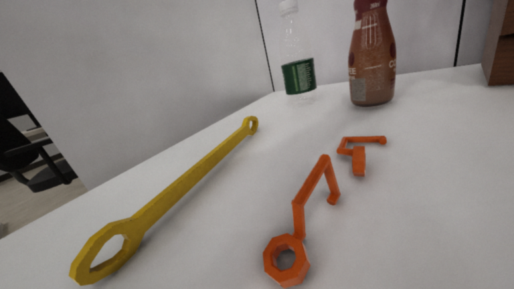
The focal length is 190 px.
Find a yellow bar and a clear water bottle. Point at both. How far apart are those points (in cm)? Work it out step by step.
Yellow bar: at (169, 195), depth ≈ 16.4 cm
Clear water bottle: at (300, 76), depth ≈ 34.3 cm
Gap in the image plane ≈ 22.3 cm
Depth gap = 34.3 - 16.4 = 17.9 cm
Straight-line distance = √(gap in the image plane² + depth gap²) = √(22.3² + 17.9²) = 28.6 cm
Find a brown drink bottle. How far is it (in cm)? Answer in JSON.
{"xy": [373, 67], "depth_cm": 25.5}
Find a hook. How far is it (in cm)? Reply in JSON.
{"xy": [285, 281], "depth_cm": 9.0}
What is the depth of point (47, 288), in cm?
12.9
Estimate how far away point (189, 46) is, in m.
0.384
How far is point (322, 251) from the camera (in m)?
0.106
